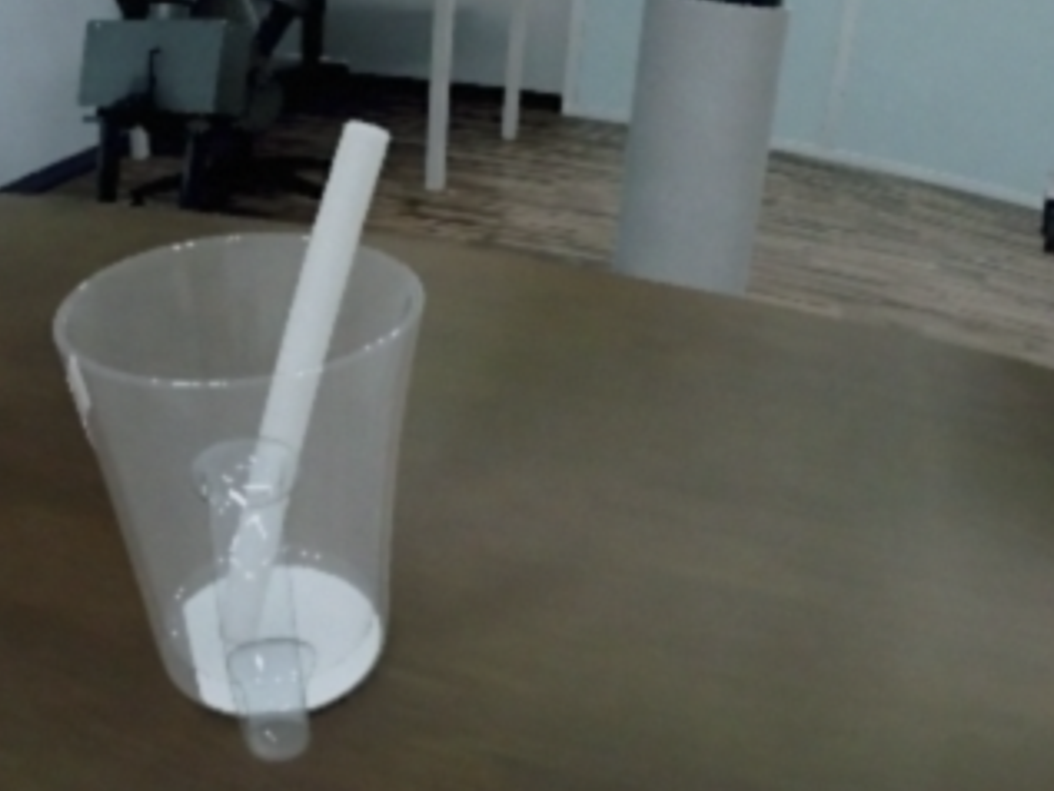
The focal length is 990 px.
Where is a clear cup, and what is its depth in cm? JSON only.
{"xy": [304, 476], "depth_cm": 19.7}
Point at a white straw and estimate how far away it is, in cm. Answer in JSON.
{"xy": [317, 280], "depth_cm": 22.7}
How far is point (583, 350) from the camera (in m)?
0.432
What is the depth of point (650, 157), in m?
1.015
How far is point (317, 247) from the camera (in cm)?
22.6
